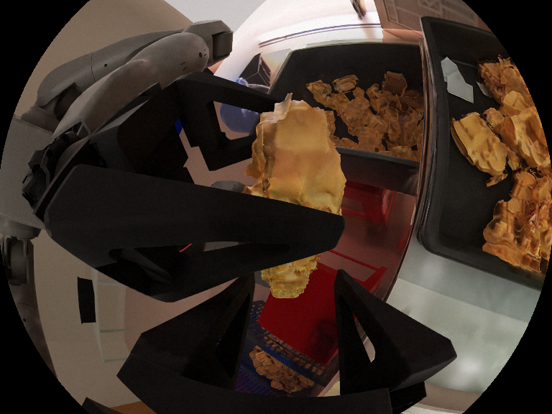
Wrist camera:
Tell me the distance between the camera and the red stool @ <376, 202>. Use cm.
61.0
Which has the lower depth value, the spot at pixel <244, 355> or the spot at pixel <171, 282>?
spot at pixel <171, 282>
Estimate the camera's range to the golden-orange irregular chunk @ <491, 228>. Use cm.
11.8
